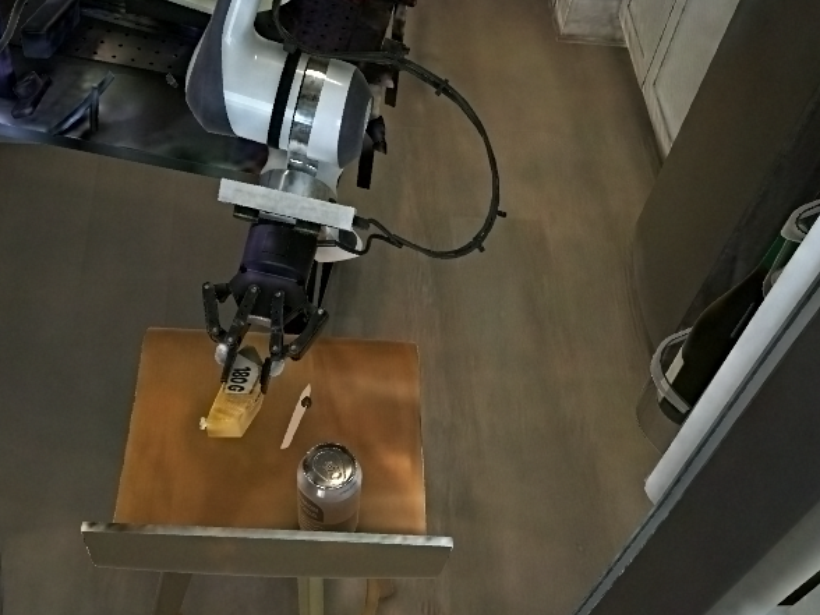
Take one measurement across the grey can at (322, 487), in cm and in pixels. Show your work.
Actual size ≈ 6.4 cm
Edges: (297, 487), (360, 487)
Size in pixels = 360 − 297 = 63 px
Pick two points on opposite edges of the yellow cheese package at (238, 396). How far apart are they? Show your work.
Actual size ≈ 9.3 cm
Edges: (217, 436), (260, 358)
Size in pixels = √((260 − 217)² + (436 − 358)²) = 89 px
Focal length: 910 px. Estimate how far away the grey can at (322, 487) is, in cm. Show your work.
Depth = focal length × actual size / size in pixels = 910 × 6.4 / 63 = 92.4 cm
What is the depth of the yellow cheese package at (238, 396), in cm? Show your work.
Depth = focal length × actual size / size in pixels = 910 × 9.3 / 89 = 95.1 cm
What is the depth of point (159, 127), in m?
1.150
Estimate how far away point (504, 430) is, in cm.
183.1
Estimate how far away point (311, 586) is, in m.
1.090
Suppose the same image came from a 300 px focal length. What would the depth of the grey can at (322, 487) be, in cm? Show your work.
Depth = focal length × actual size / size in pixels = 300 × 6.4 / 63 = 30.5 cm
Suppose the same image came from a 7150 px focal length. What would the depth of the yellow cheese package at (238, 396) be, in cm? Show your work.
Depth = focal length × actual size / size in pixels = 7150 × 9.3 / 89 = 747.1 cm
